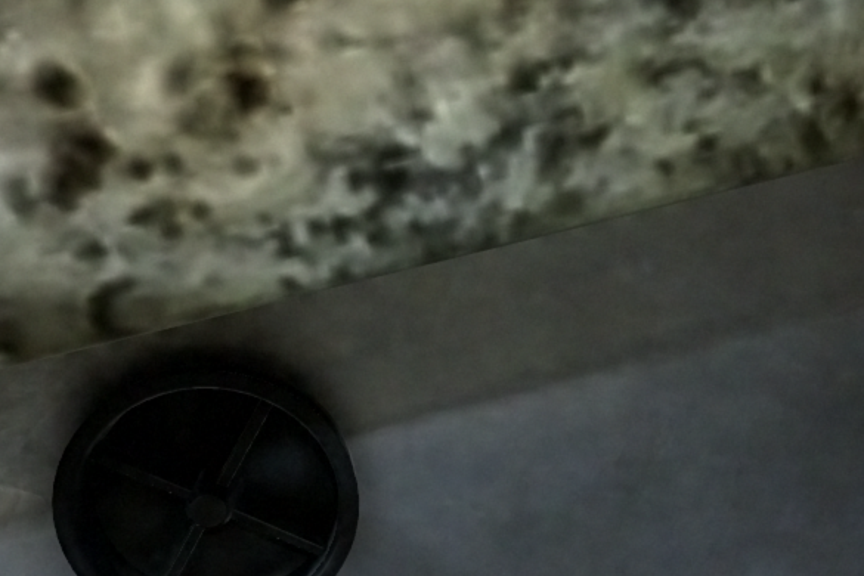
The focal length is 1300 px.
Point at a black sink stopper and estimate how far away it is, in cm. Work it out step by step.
Pixel: (135, 491)
Endpoints: (51, 501), (358, 495)
Apparent size = sqrt((358 - 51)**2 + (501 - 495)**2) = 307 px
Real size ~ 8.2 cm
Depth = focal length * real size / apparent size = 1300 * 8.2 / 307 = 34.7 cm
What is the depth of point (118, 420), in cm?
35.6
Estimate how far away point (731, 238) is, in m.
0.38
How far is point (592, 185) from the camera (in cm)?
20.8
